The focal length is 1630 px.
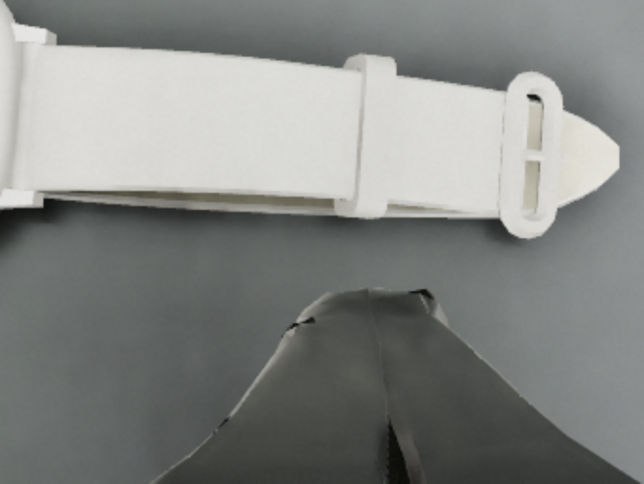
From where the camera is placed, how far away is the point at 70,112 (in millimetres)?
186

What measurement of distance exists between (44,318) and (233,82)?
4.2 cm

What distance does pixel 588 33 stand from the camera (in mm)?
206

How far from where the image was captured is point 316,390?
80 mm

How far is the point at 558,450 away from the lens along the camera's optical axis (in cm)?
7.1

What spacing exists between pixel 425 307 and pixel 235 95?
0.087 m

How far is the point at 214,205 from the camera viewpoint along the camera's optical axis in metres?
0.200

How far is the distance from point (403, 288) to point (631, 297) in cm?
2.9

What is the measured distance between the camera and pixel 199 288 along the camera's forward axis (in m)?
0.203

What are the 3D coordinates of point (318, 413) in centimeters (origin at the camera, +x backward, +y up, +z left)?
(-7.6, -0.8, 0.0)

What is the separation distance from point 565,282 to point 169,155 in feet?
0.179

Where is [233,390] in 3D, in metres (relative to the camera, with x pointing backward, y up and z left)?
(-0.203, -0.018, 0.011)

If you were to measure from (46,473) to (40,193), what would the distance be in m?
0.036

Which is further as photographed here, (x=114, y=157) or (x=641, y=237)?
(x=641, y=237)

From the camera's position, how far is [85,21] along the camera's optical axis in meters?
0.204

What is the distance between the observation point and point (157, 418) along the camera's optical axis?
0.665 feet

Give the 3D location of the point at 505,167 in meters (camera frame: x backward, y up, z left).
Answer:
(-0.193, 0.009, -0.022)

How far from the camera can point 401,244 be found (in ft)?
0.670

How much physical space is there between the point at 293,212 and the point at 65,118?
32 mm
